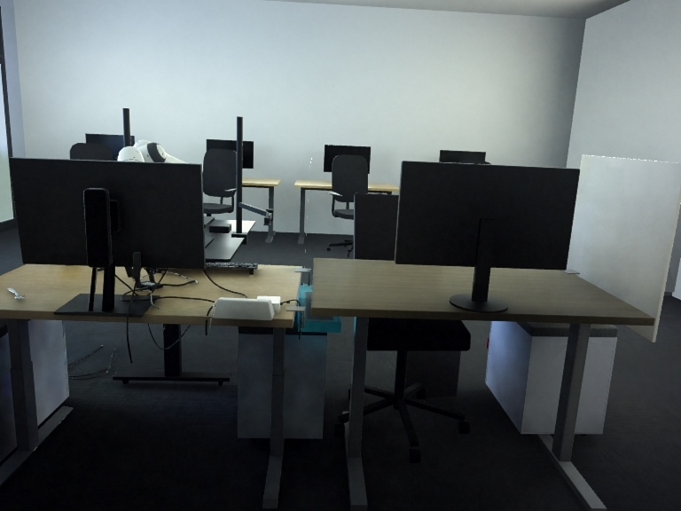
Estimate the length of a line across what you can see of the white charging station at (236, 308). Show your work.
Real size ≈ 19.0 cm
Edges: (214, 307), (273, 310)
Apparent size = sqrt((273 - 214)^2 + (310 - 307)^2) = 59 px
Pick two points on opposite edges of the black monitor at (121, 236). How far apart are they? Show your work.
Real size ≈ 61.4 cm
Edges: (19, 236), (204, 236)
Apparent size = 204 - 19 = 185 px
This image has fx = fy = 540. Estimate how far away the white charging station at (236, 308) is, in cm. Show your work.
Depth = focal length * real size / apparent size = 540 * 19.0 / 59 = 173.9 cm
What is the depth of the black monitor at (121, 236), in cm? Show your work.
Depth = focal length * real size / apparent size = 540 * 61.4 / 185 = 179.2 cm
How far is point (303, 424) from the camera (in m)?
2.36
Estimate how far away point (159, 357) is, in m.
3.24
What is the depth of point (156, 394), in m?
2.79
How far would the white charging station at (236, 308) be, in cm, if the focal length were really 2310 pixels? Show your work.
Depth = focal length * real size / apparent size = 2310 * 19.0 / 59 = 743.9 cm
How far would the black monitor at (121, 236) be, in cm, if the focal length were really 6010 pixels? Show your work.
Depth = focal length * real size / apparent size = 6010 * 61.4 / 185 = 1994.7 cm
